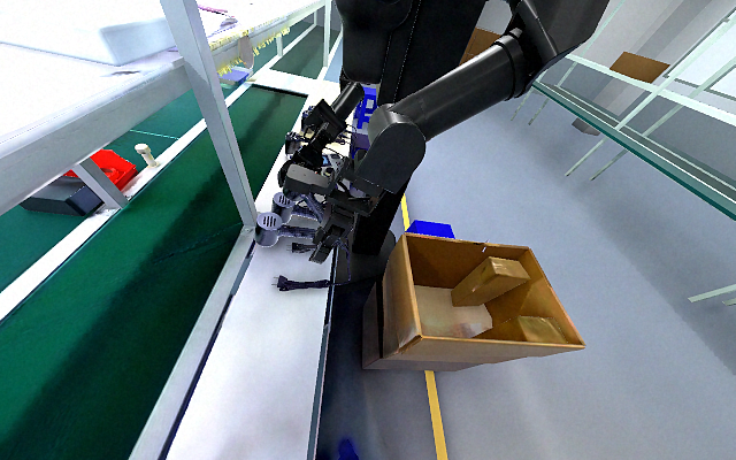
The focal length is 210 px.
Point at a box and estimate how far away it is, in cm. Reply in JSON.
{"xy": [508, 274], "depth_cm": 80.5}
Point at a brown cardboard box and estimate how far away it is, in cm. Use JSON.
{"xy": [442, 331], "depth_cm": 95.0}
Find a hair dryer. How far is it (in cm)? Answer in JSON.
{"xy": [269, 237], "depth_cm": 63.3}
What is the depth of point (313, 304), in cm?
60.0
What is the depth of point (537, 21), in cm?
23.3
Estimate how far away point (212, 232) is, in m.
0.689
